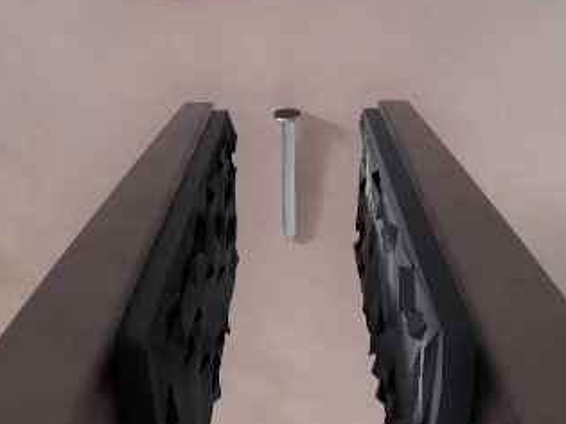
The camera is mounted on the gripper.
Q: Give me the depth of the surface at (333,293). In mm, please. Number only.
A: 122
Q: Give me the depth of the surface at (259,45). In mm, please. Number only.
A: 105
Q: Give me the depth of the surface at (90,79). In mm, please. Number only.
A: 107
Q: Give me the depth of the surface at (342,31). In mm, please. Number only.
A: 103
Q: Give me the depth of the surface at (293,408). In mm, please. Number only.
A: 133
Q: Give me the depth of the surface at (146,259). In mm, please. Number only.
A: 47
